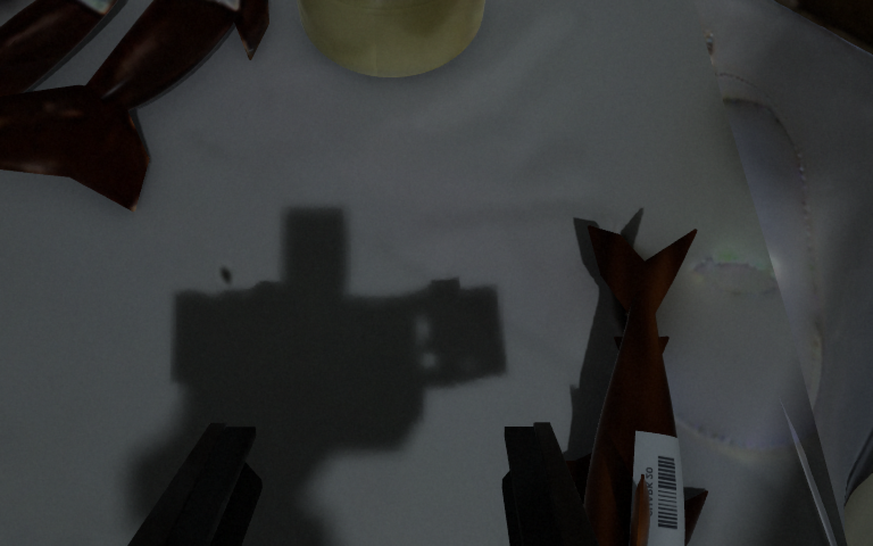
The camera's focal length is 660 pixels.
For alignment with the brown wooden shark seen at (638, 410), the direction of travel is right.
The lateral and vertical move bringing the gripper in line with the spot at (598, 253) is 3 inches right and 0 inches up.
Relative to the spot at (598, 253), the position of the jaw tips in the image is lower.
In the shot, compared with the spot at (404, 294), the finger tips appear lower.
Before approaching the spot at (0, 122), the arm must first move 7 inches left and 3 inches up.
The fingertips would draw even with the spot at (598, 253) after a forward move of 5 inches.
